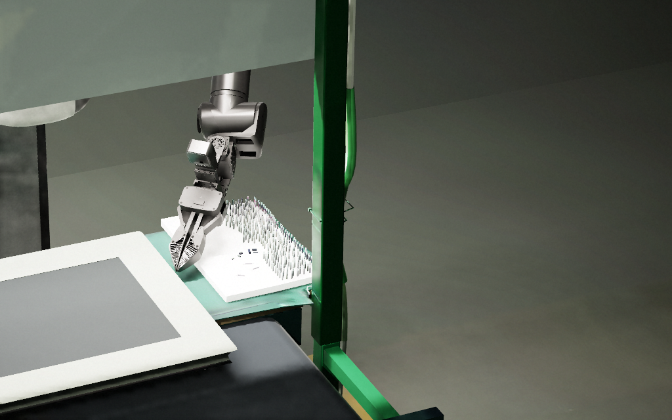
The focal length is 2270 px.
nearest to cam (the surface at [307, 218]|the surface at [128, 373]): surface at [128, 373]
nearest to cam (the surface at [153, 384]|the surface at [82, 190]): surface at [153, 384]
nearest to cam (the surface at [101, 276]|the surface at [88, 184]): surface at [101, 276]
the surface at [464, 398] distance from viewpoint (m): 5.26
